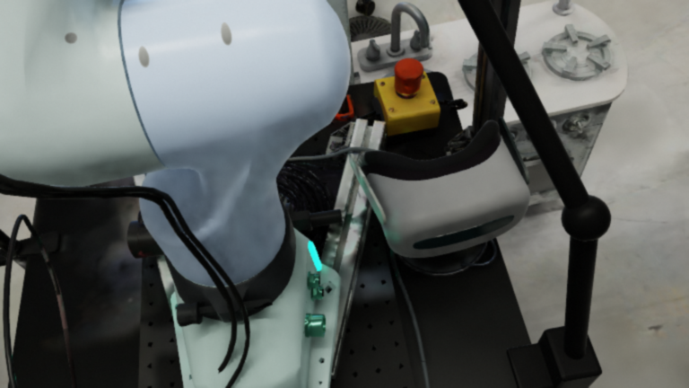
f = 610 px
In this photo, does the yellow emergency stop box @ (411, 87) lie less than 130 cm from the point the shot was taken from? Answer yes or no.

yes

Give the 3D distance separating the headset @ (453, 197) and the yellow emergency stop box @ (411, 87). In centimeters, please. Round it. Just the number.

21

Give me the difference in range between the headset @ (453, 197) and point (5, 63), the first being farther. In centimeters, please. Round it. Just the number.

30

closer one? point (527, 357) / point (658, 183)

point (527, 357)

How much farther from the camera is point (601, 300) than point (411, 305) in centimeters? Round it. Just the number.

72

